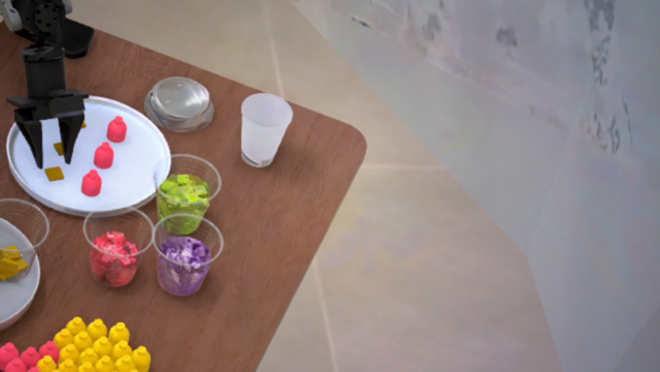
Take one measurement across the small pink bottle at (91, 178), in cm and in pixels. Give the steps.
Real size ≈ 4.2 cm
Opposite edges: (91, 169), (91, 197)
Apparent size = 197 - 169 = 28 px
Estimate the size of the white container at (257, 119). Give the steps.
Real size ≈ 11.0 cm
Opposite edges: (267, 93), (267, 166)
Apparent size = 166 - 93 = 73 px
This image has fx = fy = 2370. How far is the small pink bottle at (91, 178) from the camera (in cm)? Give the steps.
Distance from the camera = focal length · real size / apparent size = 2370 · 4.2 / 28 = 355.5 cm
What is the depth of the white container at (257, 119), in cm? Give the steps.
Distance from the camera = focal length · real size / apparent size = 2370 · 11.0 / 73 = 357.1 cm
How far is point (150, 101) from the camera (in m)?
3.541
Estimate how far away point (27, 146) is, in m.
3.431
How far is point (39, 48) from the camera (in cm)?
337.0
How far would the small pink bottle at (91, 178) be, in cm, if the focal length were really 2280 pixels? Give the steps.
Distance from the camera = focal length · real size / apparent size = 2280 · 4.2 / 28 = 342.0 cm
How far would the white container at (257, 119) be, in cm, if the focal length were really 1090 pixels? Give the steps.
Distance from the camera = focal length · real size / apparent size = 1090 · 11.0 / 73 = 164.2 cm
